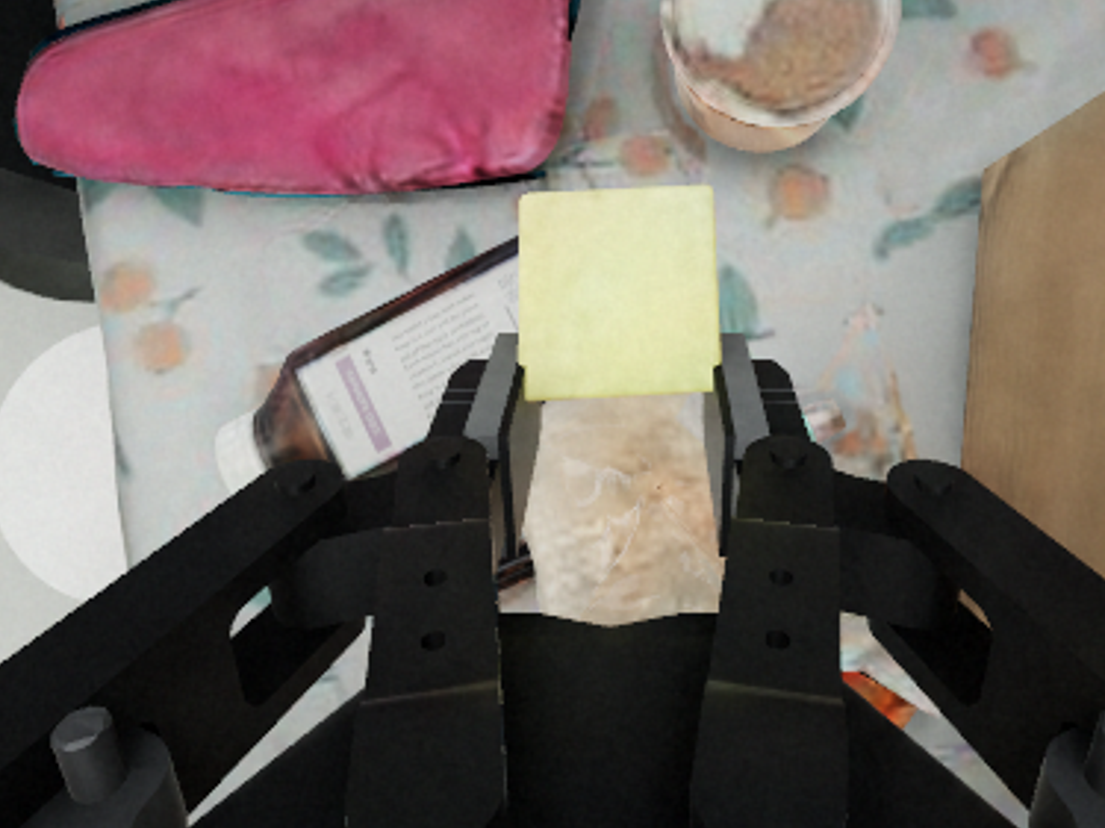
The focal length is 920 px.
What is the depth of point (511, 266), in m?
0.319
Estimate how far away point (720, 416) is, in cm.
13.8
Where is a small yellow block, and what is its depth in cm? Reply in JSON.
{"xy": [655, 248], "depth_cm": 15.2}
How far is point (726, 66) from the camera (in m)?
0.300
